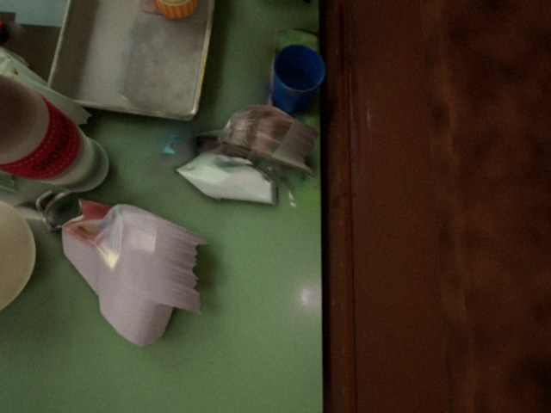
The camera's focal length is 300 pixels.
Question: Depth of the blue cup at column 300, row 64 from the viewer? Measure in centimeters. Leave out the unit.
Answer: 50.5

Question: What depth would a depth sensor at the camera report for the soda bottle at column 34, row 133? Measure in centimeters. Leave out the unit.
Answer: 30.3

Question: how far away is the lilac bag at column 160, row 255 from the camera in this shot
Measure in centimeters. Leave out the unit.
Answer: 40.3

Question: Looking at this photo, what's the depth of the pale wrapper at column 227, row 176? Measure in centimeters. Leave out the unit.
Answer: 48.8

